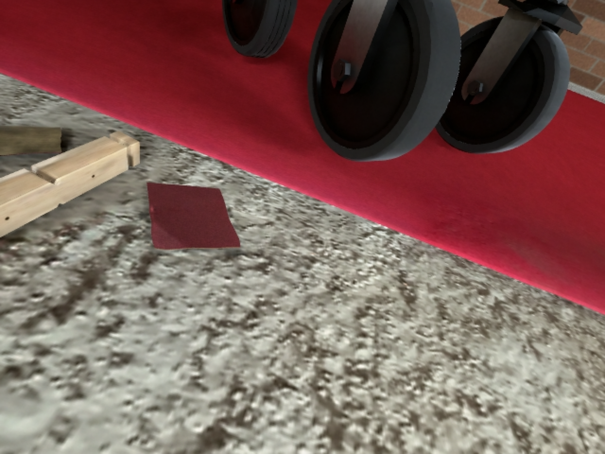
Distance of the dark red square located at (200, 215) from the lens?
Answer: around 11.7 inches
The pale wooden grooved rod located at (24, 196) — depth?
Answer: around 9.0 inches
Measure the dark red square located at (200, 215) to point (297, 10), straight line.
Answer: around 45.1 inches
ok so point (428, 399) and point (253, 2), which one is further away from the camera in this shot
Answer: point (253, 2)
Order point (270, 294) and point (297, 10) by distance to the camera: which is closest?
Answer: point (270, 294)
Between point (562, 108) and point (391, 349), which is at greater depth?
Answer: point (562, 108)
